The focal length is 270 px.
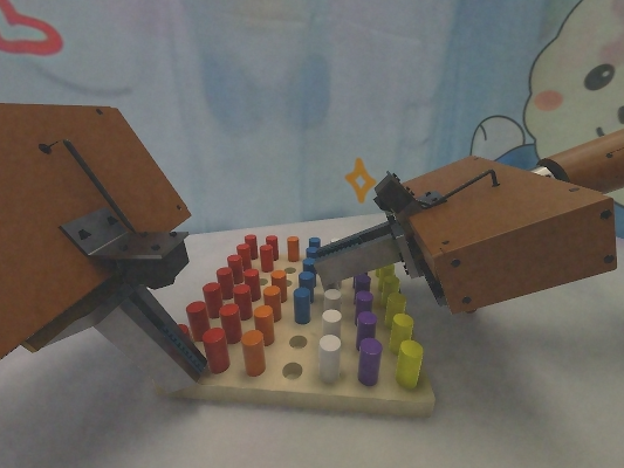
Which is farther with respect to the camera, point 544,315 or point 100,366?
point 544,315

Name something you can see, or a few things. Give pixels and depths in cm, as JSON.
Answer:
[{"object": "red peg", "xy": [214, 336], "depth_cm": 18.3}, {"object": "orange peg", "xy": [266, 317], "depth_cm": 20.0}, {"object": "blue peg", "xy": [301, 317], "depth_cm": 22.9}, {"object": "yellow peg", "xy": [400, 327], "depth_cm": 18.8}, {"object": "white peg", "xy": [330, 357], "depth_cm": 17.1}]

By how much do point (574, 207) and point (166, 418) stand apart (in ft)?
0.868

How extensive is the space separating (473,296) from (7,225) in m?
0.219

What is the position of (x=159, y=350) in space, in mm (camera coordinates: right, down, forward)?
(-88, 68, 162)

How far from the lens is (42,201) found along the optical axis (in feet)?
0.414

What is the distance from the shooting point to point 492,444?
157mm

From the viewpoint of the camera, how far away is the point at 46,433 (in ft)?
0.570

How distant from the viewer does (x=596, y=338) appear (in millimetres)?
228

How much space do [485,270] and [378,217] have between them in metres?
0.384

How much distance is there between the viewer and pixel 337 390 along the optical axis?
175mm

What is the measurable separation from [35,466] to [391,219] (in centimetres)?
27.3

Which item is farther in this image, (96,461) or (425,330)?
(425,330)

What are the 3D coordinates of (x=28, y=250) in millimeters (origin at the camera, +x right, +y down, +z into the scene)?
(-113, 7, 114)

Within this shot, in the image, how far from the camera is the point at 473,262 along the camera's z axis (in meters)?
0.142

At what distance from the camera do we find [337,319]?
0.639 feet

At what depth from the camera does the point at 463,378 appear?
0.197 meters

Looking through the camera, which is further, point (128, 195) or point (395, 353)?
point (395, 353)
